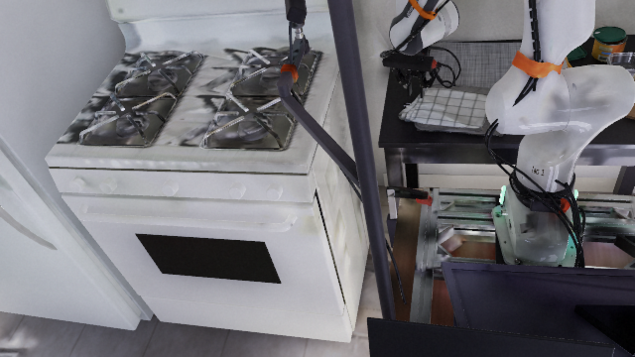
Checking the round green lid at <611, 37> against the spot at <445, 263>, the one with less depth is the spot at <445, 263>.
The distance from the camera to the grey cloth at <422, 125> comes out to 1.52 m.
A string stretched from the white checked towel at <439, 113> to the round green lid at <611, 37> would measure 0.56 m.
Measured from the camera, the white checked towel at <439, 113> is 1.53 m away.
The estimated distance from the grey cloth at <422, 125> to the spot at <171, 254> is 0.86 m.
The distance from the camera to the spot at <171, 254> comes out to 1.63 m.
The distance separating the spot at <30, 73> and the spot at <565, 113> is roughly 1.36 m.
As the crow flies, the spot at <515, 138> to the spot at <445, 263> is 0.55 m.
